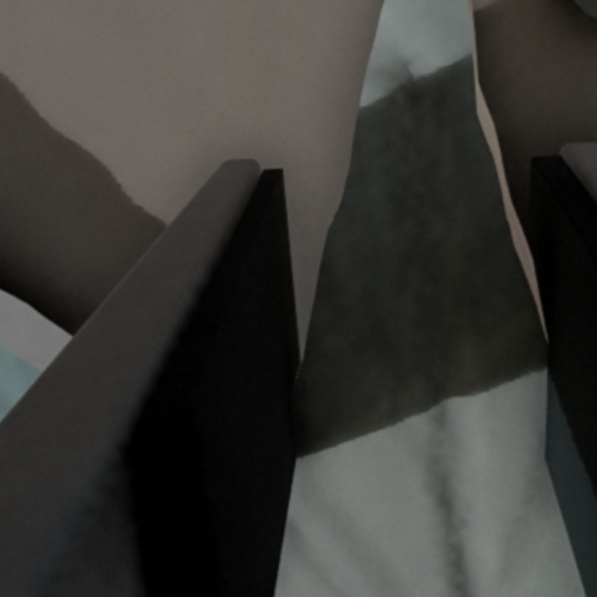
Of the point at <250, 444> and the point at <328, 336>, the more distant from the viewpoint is the point at <328, 336>.
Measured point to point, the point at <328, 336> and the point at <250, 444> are 0.023 m apart.
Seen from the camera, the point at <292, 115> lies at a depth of 0.109 m.
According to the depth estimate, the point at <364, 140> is 0.080 m from the camera.
